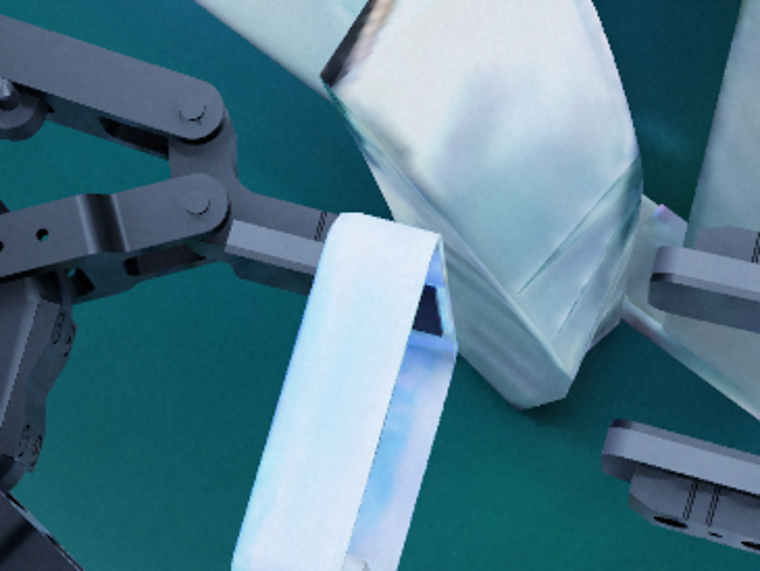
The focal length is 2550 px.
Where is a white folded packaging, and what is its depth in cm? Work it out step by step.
Pixel: (500, 163)
Edge pixels: (389, 210), (622, 91)
Size in the image = √((622 − 389)² + (210 − 91)²) = 262 px
Real size ≈ 8.6 cm
Depth = focal length × real size / size in the image = 2550 × 8.6 / 262 = 83.7 cm
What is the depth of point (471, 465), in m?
0.830
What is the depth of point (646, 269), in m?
0.861
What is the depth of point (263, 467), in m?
0.422
